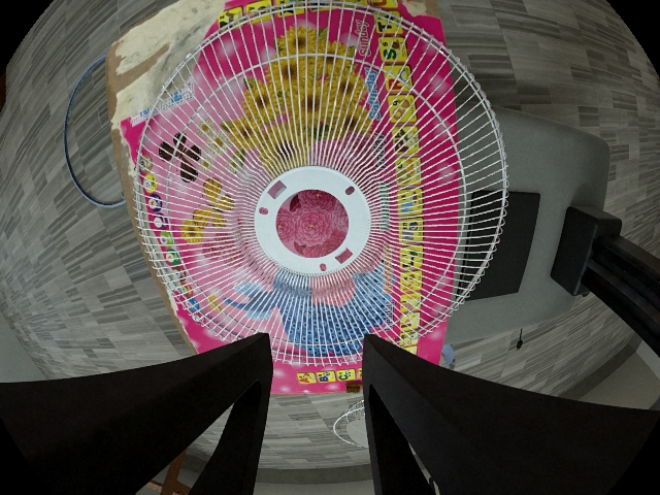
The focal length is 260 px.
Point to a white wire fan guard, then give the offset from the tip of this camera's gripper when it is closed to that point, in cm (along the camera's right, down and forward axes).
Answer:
(296, 174), offset (-2.1, -8.4, 11.1)

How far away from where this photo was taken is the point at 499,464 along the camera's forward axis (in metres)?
0.010

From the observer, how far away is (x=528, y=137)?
0.294 m

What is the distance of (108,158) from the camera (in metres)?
0.484

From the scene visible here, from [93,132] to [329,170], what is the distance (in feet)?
2.524

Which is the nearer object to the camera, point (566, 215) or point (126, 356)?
point (566, 215)

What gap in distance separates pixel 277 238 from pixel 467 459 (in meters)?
0.196

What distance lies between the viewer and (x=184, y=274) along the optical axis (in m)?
0.290

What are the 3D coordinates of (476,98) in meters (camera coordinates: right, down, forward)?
(0.334, -0.339, 0.445)

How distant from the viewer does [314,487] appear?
1.110 m

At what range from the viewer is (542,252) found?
14.77 inches

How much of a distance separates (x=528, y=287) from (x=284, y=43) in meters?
0.570

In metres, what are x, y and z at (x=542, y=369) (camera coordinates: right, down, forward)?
(1.081, 0.620, 0.872)

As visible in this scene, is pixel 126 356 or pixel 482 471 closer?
pixel 482 471

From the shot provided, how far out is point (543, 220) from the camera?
0.349 meters

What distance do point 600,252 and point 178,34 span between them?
2.192 feet

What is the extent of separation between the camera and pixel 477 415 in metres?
0.018

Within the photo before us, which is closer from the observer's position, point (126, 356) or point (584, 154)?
point (584, 154)
